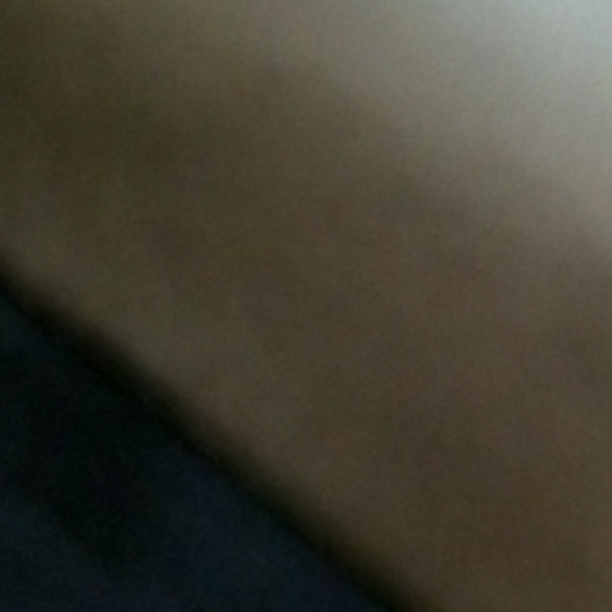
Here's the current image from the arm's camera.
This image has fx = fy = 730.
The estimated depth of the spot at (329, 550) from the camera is 18.9 cm.
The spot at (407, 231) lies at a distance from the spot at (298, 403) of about 5.2 cm.
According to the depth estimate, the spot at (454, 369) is 17.4 cm from the camera.
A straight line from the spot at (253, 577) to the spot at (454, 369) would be 7.7 cm long.
